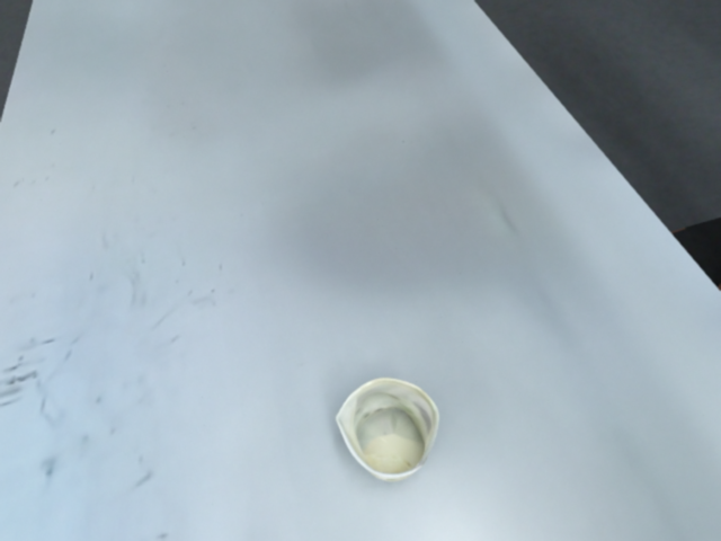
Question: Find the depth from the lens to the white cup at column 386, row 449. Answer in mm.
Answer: roughly 395 mm

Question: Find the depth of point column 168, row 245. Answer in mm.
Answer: roughly 542 mm

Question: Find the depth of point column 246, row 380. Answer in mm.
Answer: roughly 442 mm

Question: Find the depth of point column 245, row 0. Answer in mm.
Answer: roughly 853 mm

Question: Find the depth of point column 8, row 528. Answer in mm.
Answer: roughly 385 mm

